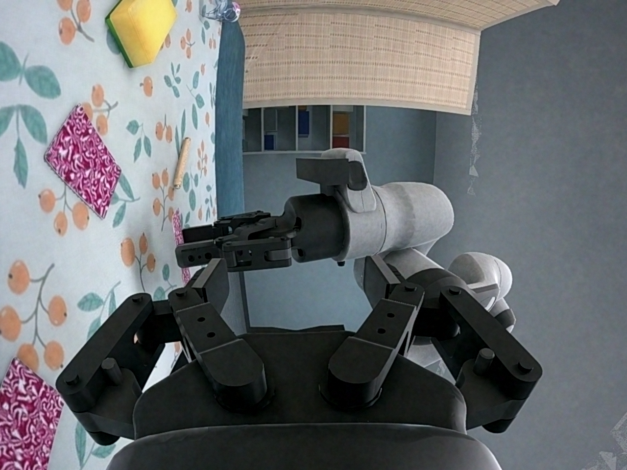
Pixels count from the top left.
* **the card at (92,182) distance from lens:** 176 mm
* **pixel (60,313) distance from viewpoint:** 134 mm
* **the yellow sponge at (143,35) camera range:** 176 mm
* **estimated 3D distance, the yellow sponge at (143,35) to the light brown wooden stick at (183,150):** 202 mm
